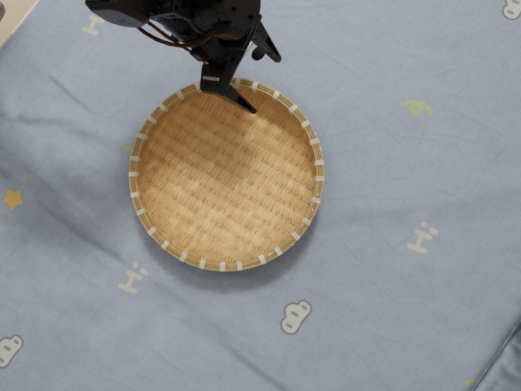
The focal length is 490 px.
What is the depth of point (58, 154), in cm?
80.8
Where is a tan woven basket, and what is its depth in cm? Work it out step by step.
Position in the image: (258, 202)
Edges: (129, 185), (324, 165)
Size in pixels = √((324 − 129)² + (185 − 165)²) = 196 px
Physical size ≈ 28.2 cm
Depth = focal length × physical size ÷ size in pixels = 490 × 28.2 ÷ 196 = 70.5 cm
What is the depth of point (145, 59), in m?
0.820
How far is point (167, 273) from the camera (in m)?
0.766
